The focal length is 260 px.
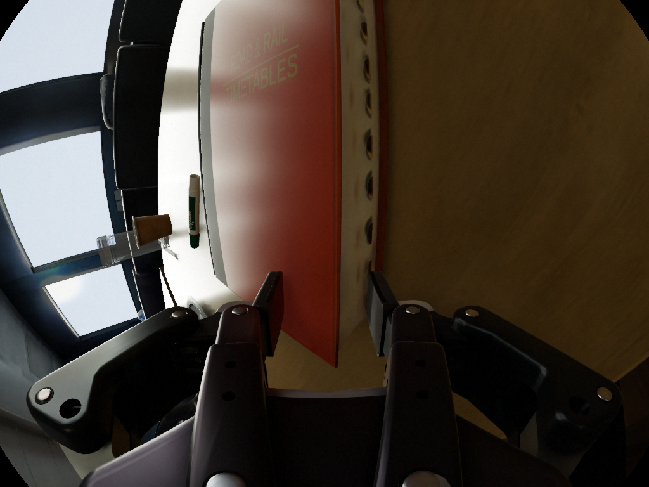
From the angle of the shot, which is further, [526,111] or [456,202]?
[456,202]

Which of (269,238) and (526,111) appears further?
(269,238)

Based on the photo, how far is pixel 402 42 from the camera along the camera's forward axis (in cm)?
10.4

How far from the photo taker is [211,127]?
166mm

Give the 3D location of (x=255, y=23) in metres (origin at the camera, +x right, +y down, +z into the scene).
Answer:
(-0.038, -0.122, 0.107)

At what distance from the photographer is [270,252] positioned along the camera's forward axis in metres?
0.143

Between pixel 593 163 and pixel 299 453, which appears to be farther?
pixel 593 163

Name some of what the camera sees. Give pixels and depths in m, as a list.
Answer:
- brown paper cup (149, 224): 0.506 m
- green marker (192, 191): 0.335 m

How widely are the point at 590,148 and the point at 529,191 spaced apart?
35mm

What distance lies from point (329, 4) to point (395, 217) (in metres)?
0.109

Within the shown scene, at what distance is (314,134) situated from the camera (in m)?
0.099

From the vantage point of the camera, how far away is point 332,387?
0.732ft

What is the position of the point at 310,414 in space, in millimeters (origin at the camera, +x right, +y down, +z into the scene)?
(-2, 31, 41)

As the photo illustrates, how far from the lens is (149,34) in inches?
36.01

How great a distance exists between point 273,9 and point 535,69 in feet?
0.414

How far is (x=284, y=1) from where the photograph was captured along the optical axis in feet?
0.292

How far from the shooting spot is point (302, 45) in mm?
91

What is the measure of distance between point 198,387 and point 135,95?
1817 millimetres
